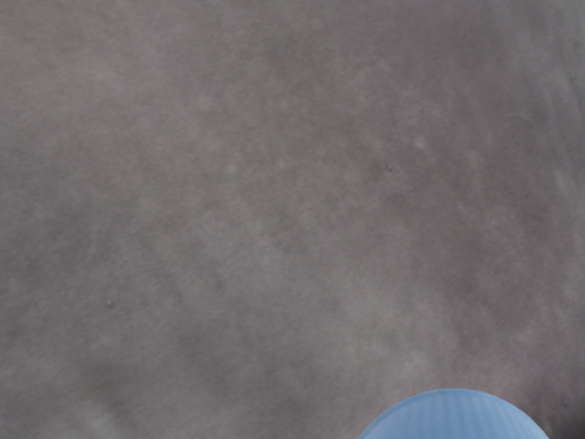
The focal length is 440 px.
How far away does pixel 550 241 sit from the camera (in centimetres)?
33.7

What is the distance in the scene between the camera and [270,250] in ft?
1.173

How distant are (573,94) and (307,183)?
0.913 feet

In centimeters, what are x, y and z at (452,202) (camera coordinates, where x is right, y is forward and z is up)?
(13.4, 36.2, 1.5)

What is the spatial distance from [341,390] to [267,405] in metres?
0.049

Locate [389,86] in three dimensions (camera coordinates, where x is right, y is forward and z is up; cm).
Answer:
(9.2, 41.7, 11.7)

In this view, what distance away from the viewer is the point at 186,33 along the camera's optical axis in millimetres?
450

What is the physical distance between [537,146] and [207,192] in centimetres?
28.5

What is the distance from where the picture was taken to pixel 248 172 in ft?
1.272

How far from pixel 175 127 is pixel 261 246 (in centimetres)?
11.7

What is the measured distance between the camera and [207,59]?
1.434 ft

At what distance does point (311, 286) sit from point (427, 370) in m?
0.106

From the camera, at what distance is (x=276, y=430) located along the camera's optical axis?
0.983 ft

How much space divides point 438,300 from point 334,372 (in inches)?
3.76

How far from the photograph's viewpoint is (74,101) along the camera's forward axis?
1.392 feet

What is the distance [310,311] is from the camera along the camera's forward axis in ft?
1.093

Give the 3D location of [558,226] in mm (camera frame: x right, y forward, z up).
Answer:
(229, 343, -3)

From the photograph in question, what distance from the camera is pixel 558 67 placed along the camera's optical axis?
0.418 m
